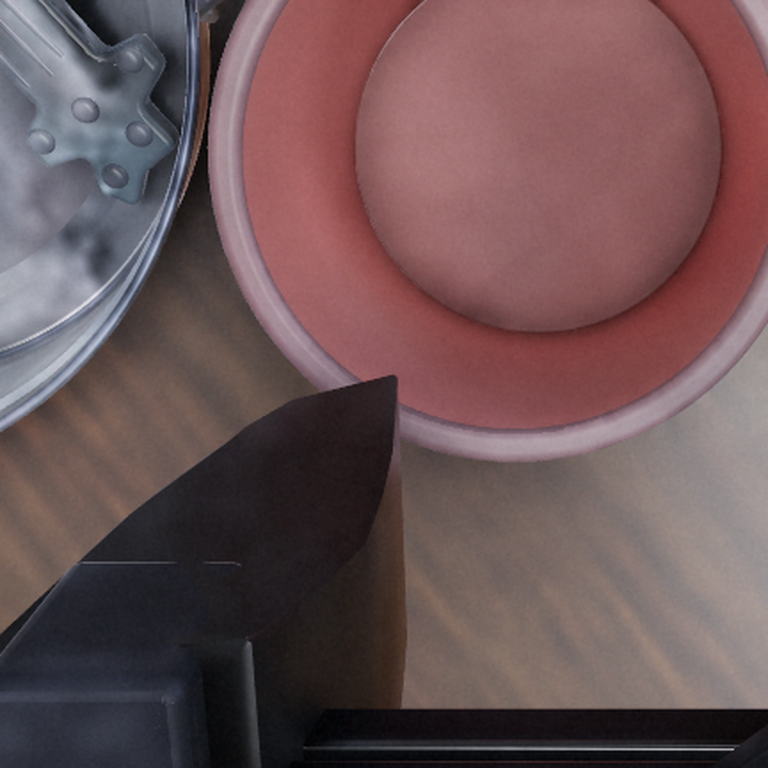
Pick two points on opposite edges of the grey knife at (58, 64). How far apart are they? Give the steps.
Actual size: about 1.6 cm
Edges: (25, 137), (80, 19)
Size in pixels = sqrt((80 - 25)^2 + (137 - 19)^2) = 130 px
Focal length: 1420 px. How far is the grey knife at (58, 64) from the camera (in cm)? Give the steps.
Depth = focal length * actual size / size in pixels = 1420 * 1.6 / 130 = 17.5 cm
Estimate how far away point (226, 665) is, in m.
0.075
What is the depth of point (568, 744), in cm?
8.4
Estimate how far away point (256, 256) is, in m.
0.142
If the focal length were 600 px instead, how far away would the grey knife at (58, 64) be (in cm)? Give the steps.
Depth = focal length * actual size / size in pixels = 600 * 1.6 / 130 = 7.4 cm
